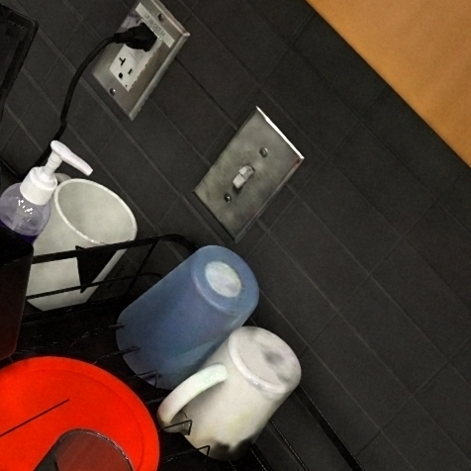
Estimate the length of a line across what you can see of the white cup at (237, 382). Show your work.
Actual size ≈ 12.1 cm
Edge pixels: (191, 444), (274, 334)
Size in pixels = √((274 − 191)² + (444 − 334)²) = 138 px
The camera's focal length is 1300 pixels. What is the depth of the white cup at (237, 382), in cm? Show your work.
Distance from the camera = focal length × actual size ÷ size in pixels = 1300 × 12.1 ÷ 138 = 114.0 cm
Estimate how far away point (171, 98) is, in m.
1.24
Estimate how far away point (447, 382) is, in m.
1.09
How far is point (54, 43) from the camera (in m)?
1.32
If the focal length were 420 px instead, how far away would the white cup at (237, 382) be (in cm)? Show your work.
Distance from the camera = focal length × actual size ÷ size in pixels = 420 × 12.1 ÷ 138 = 36.8 cm
